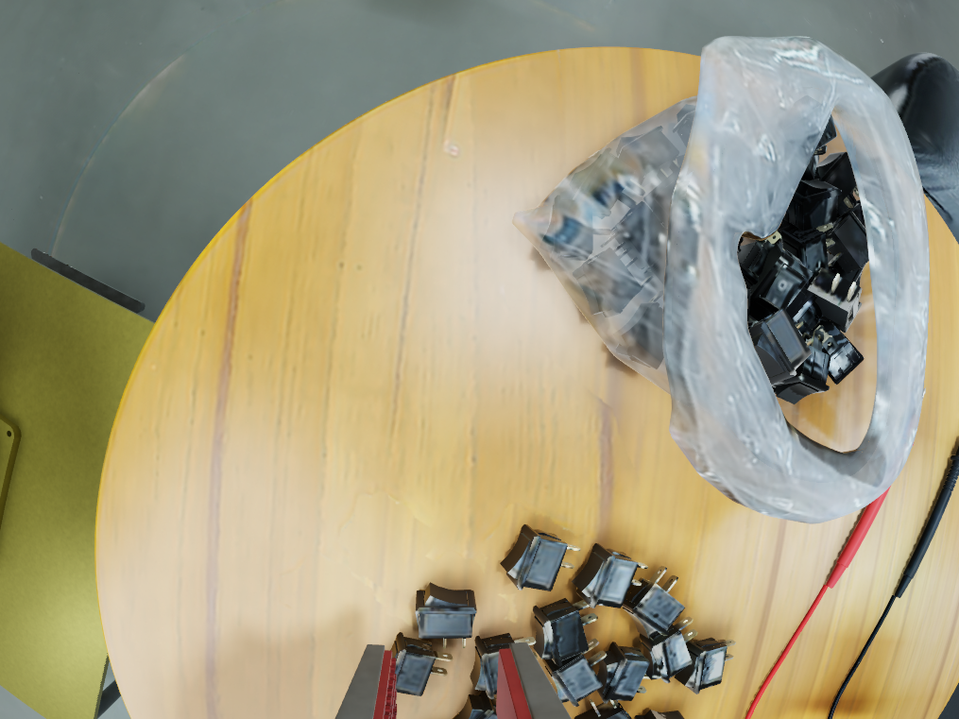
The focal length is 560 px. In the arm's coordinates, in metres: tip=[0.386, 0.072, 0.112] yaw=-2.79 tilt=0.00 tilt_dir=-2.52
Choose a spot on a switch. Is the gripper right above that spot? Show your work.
Switch: at (443, 611)
Where the gripper would land: (442, 612)
Error right in the image: about 0.000 m
Error up in the image: about 0.001 m
Image right, in the arm's axes = (cos(yaw), sin(yaw)) = (cos(-2.79), sin(-2.79)) = (-0.939, -0.344)
Image up, in the arm's axes = (-sin(yaw), cos(yaw)) = (0.344, -0.939)
Move = error right * image right + error up * image up = 0.000 * (-0.939, -0.344) + 0.001 * (0.344, -0.939) = (0.000, -0.001) m
New position = tip + move = (0.386, 0.072) + (0.000, -0.001) = (0.386, 0.071) m
Distance to move = sqrt(0.000^2 + (-0.001)^2) = 0.001 m
Lined up (within 0.02 m)? 0.001 < 0.02, so yes
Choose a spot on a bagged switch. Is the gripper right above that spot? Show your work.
Bagged switch: at (785, 278)
Where the gripper would land: (442, 612)
Error right in the image: about 0.119 m
Error up in the image: about 0.112 m
Image right, in the arm's axes = (cos(yaw), sin(yaw)) = (cos(-2.79), sin(-2.79)) = (-0.939, -0.344)
Image up, in the arm's axes = (-sin(yaw), cos(yaw)) = (0.344, -0.939)
Move = error right * image right + error up * image up = 0.119 * (-0.939, -0.344) + 0.112 * (0.344, -0.939) = (-0.073, -0.146) m
New position = tip + move = (0.386, 0.072) + (-0.073, -0.146) = (0.313, -0.074) m
Distance to move = sqrt((-0.073)^2 + (-0.146)^2) = 0.163 m
Lined up (within 0.02 m)? 0.163 >= 0.02, so no
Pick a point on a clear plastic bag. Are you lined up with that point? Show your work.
Clear plastic bag: at (845, 199)
Where the gripper would land: (442, 612)
Error right in the image: about 0.167 m
Error up in the image: about 0.148 m
Image right, in the arm's axes = (cos(yaw), sin(yaw)) = (cos(-2.79), sin(-2.79)) = (-0.939, -0.344)
Image up, in the arm's axes = (-sin(yaw), cos(yaw)) = (0.344, -0.939)
Move = error right * image right + error up * image up = 0.167 * (-0.939, -0.344) + 0.148 * (0.344, -0.939) = (-0.106, -0.196) m
New position = tip + move = (0.386, 0.072) + (-0.106, -0.196) = (0.280, -0.124) m
Distance to move = sqrt((-0.106)^2 + (-0.196)^2) = 0.223 m
Lined up (within 0.02 m)? 0.223 >= 0.02, so no
